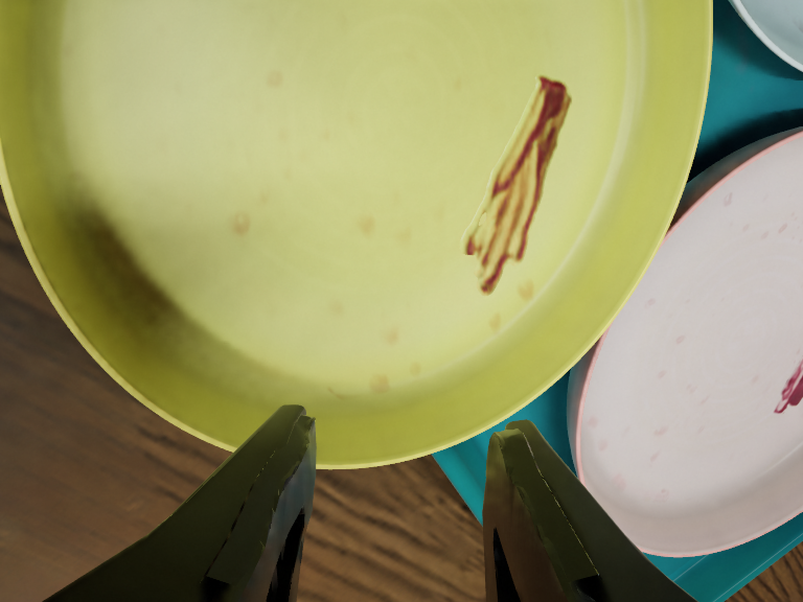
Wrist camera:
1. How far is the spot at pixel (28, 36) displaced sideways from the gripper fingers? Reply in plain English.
That's 7.3 cm to the left.
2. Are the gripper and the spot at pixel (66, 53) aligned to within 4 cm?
No
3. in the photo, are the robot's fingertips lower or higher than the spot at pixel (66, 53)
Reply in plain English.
The robot's fingertips are lower in the photo.
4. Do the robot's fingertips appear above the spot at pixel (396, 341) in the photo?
No.
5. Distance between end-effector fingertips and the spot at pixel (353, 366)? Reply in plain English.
Estimated at 10.9 cm.
